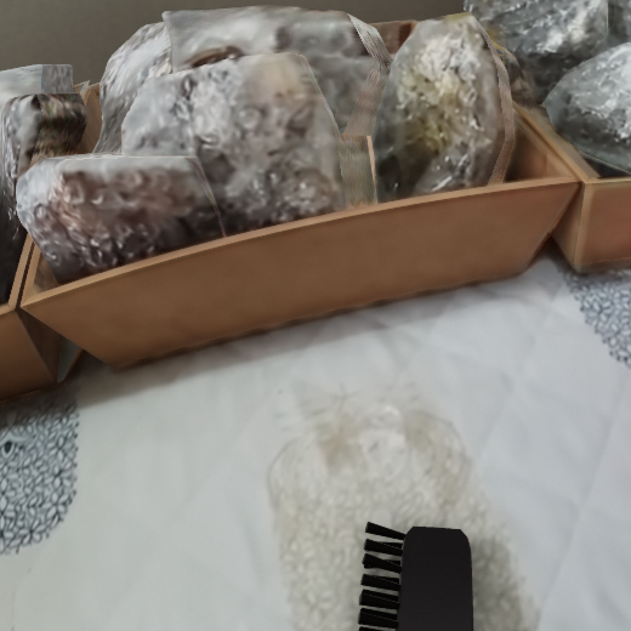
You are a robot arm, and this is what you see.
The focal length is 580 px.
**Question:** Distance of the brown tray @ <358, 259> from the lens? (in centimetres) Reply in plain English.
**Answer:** Maybe 25 centimeters.

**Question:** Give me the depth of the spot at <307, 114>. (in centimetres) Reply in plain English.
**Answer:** Depth: 22 centimeters.

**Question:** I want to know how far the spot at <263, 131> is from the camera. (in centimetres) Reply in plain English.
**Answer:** Depth: 21 centimeters.

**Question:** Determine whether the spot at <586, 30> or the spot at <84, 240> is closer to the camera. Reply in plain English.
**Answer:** The closer one is the spot at <84, 240>.

